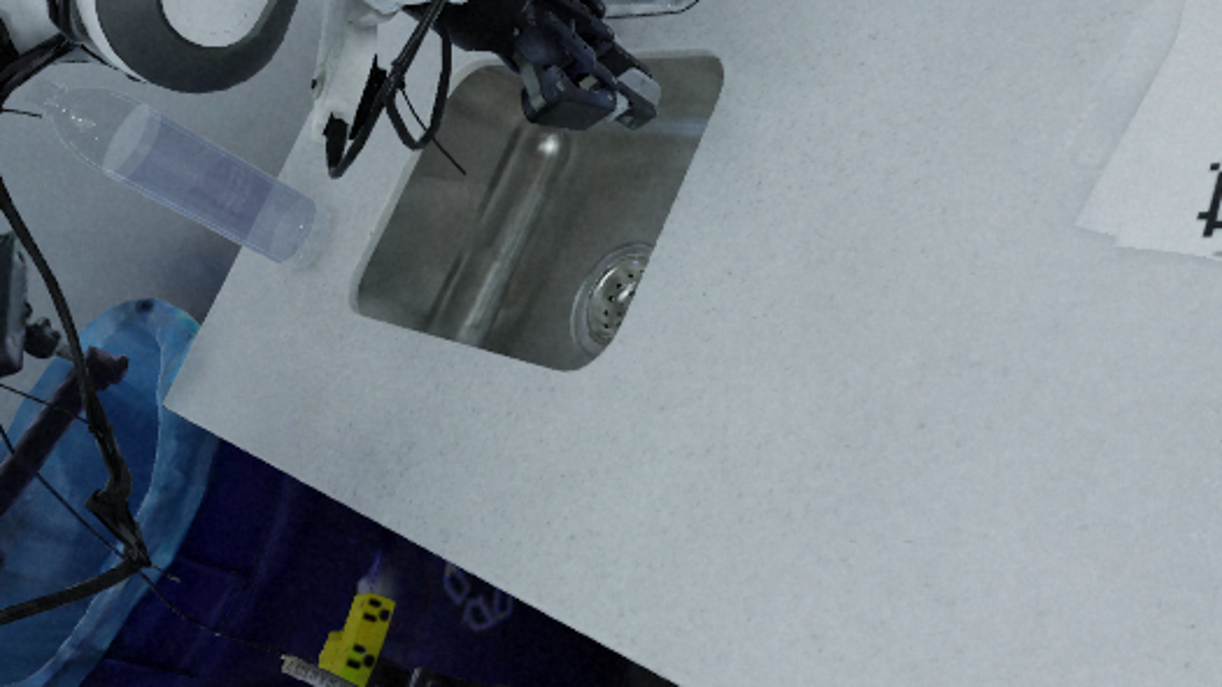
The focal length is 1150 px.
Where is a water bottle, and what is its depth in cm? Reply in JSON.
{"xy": [124, 154], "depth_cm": 98.8}
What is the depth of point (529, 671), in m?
1.638
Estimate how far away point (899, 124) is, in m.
0.697
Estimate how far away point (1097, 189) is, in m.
0.586
